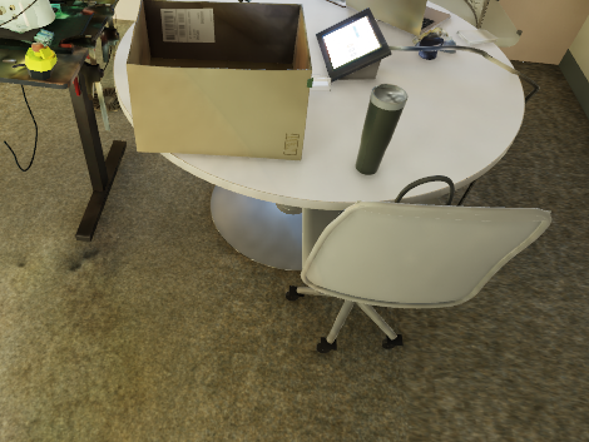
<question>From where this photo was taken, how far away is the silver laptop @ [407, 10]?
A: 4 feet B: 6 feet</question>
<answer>B</answer>
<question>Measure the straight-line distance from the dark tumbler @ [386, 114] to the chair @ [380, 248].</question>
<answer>1 foot</answer>
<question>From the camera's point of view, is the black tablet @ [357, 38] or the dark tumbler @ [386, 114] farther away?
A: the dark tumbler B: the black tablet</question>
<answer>B</answer>
